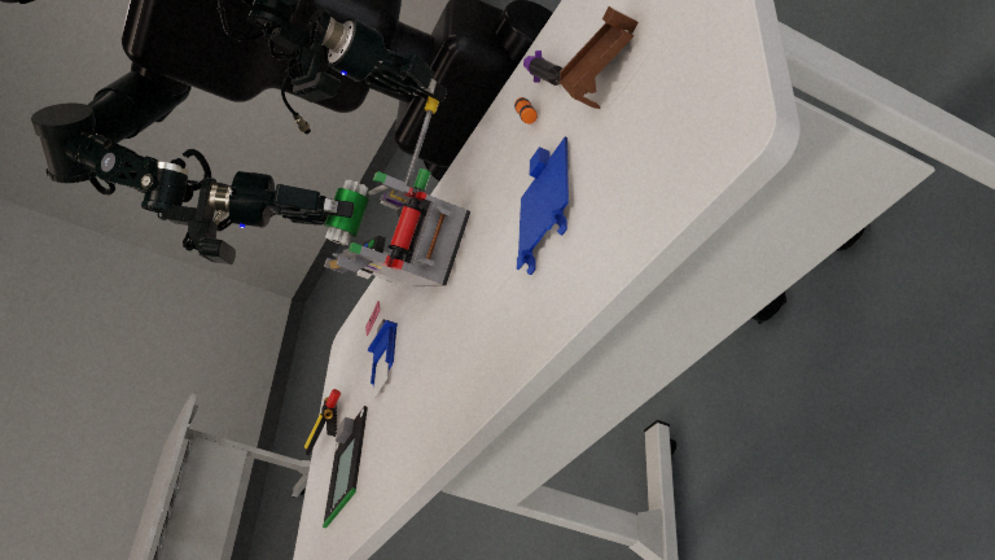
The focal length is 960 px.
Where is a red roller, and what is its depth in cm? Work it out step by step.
Location: (402, 227)
Opposite edges: (395, 259), (416, 198)
Size in the image = sqrt((416 - 395)^2 + (259 - 198)^2) = 65 px
True size: about 9.0 cm
Depth = focal length * true size / size in the image = 960 * 9.0 / 65 = 132.9 cm
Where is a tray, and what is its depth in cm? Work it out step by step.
Location: (583, 75)
Opposite edges: (575, 99), (616, 10)
Size in the image = sqrt((616 - 575)^2 + (99 - 10)^2) = 98 px
True size: about 10.4 cm
Depth = focal length * true size / size in the image = 960 * 10.4 / 98 = 101.9 cm
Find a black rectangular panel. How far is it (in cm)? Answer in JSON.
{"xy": [349, 441], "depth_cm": 151.6}
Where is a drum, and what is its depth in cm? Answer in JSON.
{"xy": [356, 196], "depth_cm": 134.2}
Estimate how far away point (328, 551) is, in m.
1.43
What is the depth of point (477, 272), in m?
1.24
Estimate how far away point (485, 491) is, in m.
1.71
